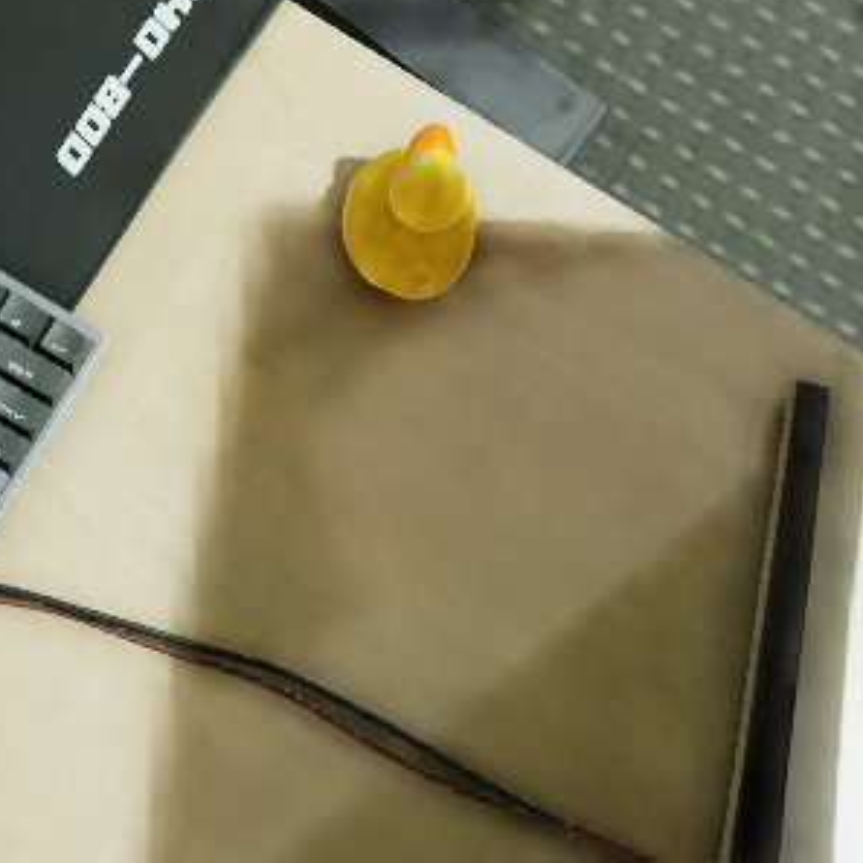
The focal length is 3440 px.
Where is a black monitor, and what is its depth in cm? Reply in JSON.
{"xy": [783, 556], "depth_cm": 160.1}
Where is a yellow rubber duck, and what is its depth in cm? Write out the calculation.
Position in the image: (411, 225)
Opposite edges: (384, 151), (434, 293)
Apparent span = √((434 - 384)² + (293 - 151)²) = 151 px
Real span ≈ 7.4 cm
Depth = focal length · real span / apparent span = 3440 · 7.4 / 151 = 168.6 cm
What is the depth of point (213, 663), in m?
1.577
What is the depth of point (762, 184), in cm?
248.4
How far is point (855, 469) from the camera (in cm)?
163.3
